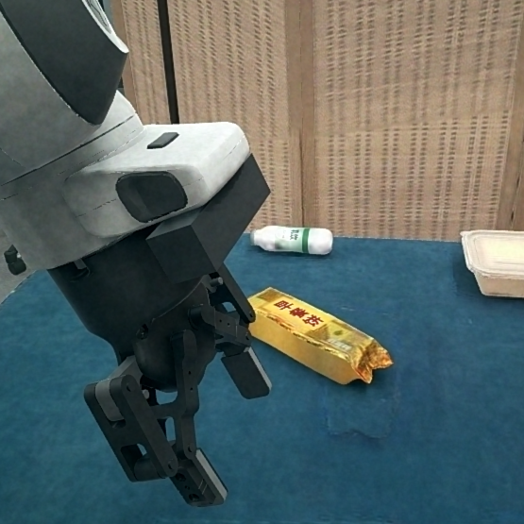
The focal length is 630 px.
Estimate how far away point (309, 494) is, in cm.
57.8
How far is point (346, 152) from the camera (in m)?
1.491
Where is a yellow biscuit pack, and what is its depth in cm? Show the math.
Position in the image: (308, 338)
Edge pixels: (303, 363), (329, 314)
Apparent size = √((329 - 303)² + (363 - 314)²) = 55 px
Actual size ≈ 6.7 cm
Distance from the camera = focal length · actual size / apparent size = 630 · 6.7 / 55 = 76.7 cm
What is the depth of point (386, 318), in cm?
81.9
